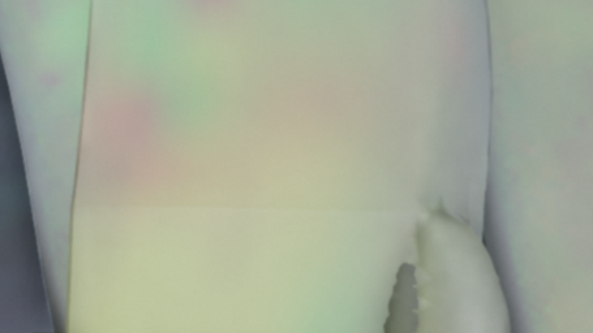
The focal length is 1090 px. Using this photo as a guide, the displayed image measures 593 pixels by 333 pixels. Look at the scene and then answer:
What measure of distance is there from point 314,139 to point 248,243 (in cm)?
1.7

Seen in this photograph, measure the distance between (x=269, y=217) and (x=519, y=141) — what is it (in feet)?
0.338

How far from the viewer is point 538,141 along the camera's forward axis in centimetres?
22.9

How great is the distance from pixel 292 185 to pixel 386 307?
20 mm

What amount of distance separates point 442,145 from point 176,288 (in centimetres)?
4.0

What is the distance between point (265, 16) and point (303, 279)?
4.0 centimetres

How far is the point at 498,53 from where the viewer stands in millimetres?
229

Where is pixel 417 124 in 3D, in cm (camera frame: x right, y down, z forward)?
(1.6, -0.6, 14.5)

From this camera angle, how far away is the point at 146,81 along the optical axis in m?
0.151

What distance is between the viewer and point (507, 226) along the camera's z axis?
230 millimetres

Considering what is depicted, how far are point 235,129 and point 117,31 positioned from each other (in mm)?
25

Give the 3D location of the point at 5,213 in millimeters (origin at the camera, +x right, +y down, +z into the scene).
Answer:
(-63, 10, 233)

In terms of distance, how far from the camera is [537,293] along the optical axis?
9.09 inches

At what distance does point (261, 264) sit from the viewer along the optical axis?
0.459ft

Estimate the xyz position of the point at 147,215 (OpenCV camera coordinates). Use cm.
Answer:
(-1.9, 0.6, 14.1)

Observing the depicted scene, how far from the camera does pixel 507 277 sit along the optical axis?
9.10 inches

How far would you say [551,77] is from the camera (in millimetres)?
229

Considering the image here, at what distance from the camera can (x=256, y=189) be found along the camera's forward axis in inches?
5.56
